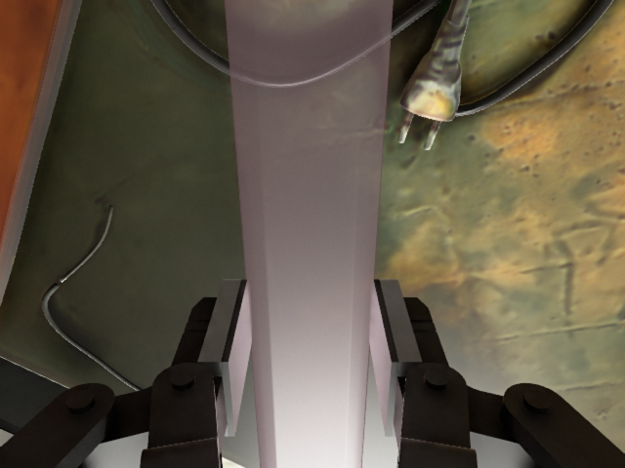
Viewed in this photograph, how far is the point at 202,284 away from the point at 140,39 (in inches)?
5.42

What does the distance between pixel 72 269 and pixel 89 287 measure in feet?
0.048

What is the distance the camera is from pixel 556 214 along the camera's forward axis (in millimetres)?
267

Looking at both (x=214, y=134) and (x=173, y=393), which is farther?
(x=214, y=134)

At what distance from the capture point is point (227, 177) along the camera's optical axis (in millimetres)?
278

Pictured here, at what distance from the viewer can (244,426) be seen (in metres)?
0.366

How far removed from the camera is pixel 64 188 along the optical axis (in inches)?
11.51

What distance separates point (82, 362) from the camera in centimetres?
35.4

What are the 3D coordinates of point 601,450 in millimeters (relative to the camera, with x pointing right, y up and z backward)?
(50, -37, -91)

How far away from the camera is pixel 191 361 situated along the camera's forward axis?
12.0cm

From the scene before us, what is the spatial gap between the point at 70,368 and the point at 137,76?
21.0 centimetres

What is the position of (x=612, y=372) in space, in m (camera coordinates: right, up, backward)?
(0.175, -0.081, -0.310)

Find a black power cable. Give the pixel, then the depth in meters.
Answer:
(161,5), 0.229 meters

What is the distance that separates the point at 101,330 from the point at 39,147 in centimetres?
13.0

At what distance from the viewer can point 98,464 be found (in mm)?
101

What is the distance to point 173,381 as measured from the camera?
0.104 m

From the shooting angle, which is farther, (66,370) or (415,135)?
(66,370)
